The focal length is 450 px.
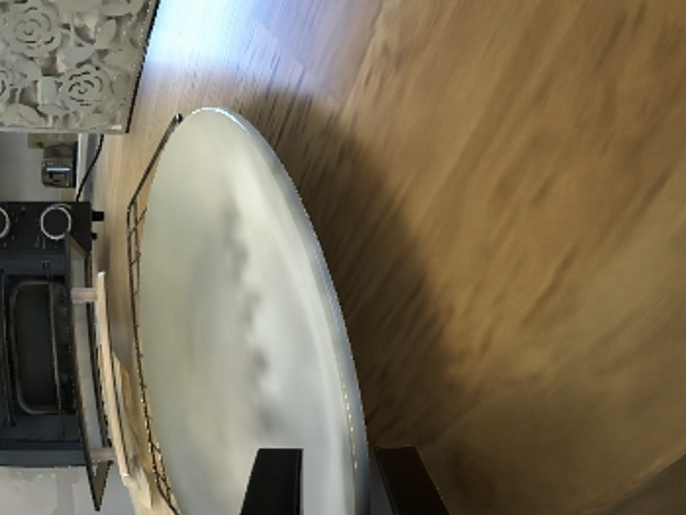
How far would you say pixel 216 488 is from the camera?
161 millimetres

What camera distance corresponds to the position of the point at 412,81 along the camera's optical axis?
0.075m

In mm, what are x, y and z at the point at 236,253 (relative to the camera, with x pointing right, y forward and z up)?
(-33, 137, 1)

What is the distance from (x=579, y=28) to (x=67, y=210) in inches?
24.36

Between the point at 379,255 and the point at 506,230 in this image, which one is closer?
the point at 506,230

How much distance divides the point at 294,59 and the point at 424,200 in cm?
6.0

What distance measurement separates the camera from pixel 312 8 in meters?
0.101

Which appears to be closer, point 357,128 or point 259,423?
point 357,128

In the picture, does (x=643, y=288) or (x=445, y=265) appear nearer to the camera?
(x=643, y=288)

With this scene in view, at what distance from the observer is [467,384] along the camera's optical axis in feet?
0.230

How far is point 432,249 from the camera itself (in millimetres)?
75

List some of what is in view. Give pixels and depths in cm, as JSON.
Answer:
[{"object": "black toaster oven", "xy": [30, 277], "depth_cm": 64.2}]

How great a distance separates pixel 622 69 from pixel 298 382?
0.095 meters

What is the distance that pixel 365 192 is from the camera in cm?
8.9

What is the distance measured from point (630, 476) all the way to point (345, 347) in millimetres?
46

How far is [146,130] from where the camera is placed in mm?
290

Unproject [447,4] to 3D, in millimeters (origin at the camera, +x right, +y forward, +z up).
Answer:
(19, 66, 42)

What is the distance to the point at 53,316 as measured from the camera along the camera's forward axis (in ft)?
2.159
